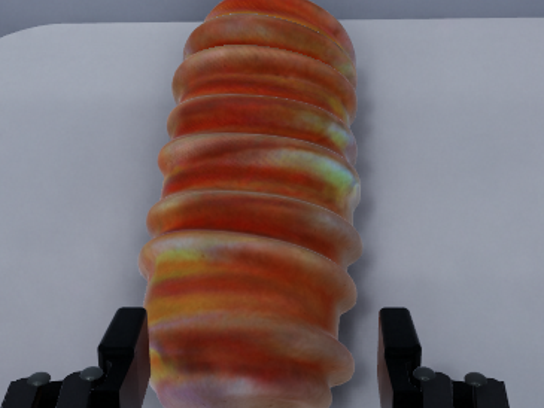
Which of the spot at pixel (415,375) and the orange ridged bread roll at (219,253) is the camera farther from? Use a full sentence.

Of the spot at pixel (415,375) and the orange ridged bread roll at (219,253), the more distant from the viewpoint is the orange ridged bread roll at (219,253).

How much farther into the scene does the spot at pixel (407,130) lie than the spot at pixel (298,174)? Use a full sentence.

From the camera, the spot at pixel (407,130) is more distant than the spot at pixel (298,174) by 5.1 centimeters.

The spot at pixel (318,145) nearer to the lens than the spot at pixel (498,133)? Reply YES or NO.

YES

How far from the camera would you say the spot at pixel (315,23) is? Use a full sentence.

The scene depth at the spot at pixel (315,23) is 26.3 centimeters.

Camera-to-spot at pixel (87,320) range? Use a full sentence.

Looking through the camera, the spot at pixel (87,320) is about 25.4 centimeters away.

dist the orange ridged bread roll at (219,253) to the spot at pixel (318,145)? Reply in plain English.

Straight-line distance, the orange ridged bread roll at (219,253) to the spot at pixel (318,145): 4.8 centimeters.

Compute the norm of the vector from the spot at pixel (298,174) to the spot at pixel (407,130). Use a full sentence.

The spot at pixel (298,174) and the spot at pixel (407,130) are 6.9 centimeters apart.

